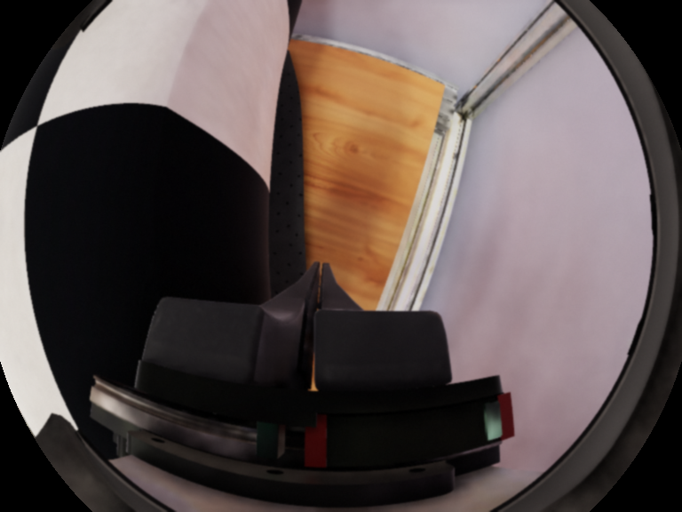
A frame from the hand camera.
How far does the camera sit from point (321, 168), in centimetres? 25.9 centimetres
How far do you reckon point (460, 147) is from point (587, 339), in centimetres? 32.5 centimetres
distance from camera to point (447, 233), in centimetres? 31.3 centimetres
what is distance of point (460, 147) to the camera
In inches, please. 12.6 inches
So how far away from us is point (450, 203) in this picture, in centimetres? 31.2 centimetres
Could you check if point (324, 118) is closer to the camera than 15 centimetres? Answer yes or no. no
